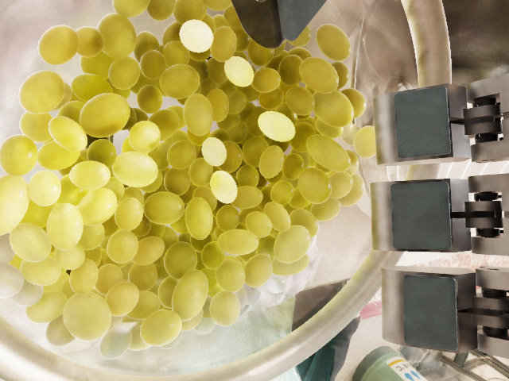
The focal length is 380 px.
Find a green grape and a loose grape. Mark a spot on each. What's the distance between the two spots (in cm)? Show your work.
Green grape: pixel (194, 118), depth ≈ 20.5 cm
Loose grape: pixel (293, 240), depth ≈ 22.9 cm
Offset across the image ≈ 8.9 cm
Depth offset = 22.9 - 20.5 = 2.4 cm
Distance = sqrt(offset across the image^2 + depth offset^2) = sqrt(8.9^2 + 2.4^2) = 9.2 cm
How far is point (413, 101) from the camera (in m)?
0.12
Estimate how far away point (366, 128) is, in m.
0.24
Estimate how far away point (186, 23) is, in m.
0.19
